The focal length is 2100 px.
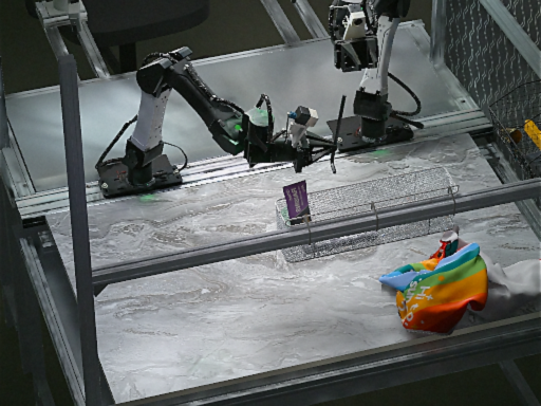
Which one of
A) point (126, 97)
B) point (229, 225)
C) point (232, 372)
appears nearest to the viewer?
point (232, 372)

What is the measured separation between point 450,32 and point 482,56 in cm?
19.8

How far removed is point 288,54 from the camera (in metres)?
5.600

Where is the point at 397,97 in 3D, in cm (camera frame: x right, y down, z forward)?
(33.0, -27.3, 543.7)

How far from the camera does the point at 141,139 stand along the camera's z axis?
16.437 feet

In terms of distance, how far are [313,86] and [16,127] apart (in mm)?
780

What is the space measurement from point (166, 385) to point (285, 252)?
16.56 inches

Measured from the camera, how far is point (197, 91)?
4.782 metres

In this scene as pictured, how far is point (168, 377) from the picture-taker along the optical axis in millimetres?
4600

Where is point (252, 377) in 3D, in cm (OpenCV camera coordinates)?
(-4.1, 38.5, 461.4)

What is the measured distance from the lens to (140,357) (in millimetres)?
4653

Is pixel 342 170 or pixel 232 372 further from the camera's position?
pixel 342 170

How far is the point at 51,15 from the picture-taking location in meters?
5.693

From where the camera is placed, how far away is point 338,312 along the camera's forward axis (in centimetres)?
477.1

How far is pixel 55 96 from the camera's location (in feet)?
17.883

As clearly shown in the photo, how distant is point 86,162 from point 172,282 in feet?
1.707

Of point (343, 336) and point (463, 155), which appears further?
point (463, 155)
